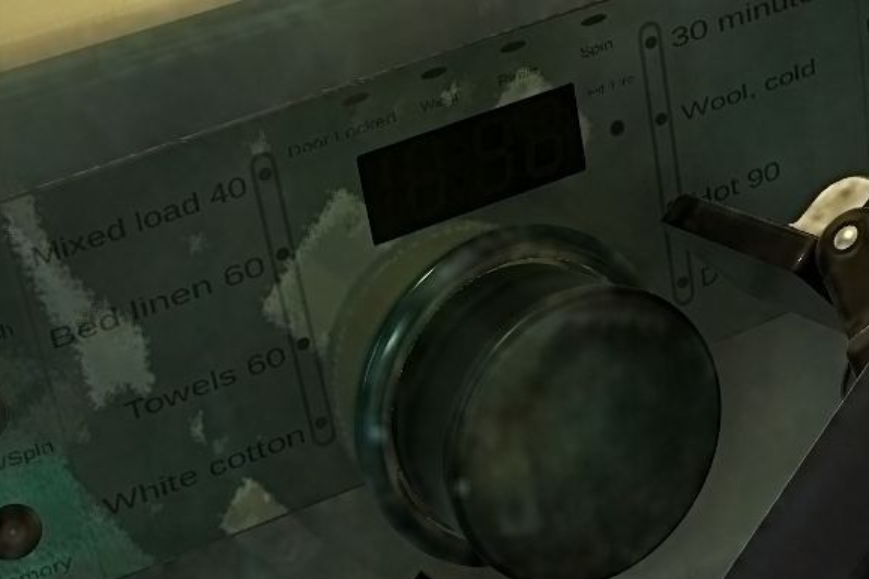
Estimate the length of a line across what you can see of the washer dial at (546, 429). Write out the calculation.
Physical size ≈ 4.9 cm
Endpoints: (451, 528), (670, 303)
Size in pixels = √((670 - 451)² + (528 - 303)²) = 314 px
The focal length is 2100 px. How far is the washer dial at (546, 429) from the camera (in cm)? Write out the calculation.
Depth = focal length · physical size / size in pixels = 2100 · 4.9 / 314 = 32.8 cm
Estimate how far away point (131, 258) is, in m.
0.31
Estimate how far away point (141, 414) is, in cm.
32.3
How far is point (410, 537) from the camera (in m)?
0.35
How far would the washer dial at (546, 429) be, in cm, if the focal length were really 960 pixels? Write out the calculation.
Depth = focal length · physical size / size in pixels = 960 · 4.9 / 314 = 15.0 cm
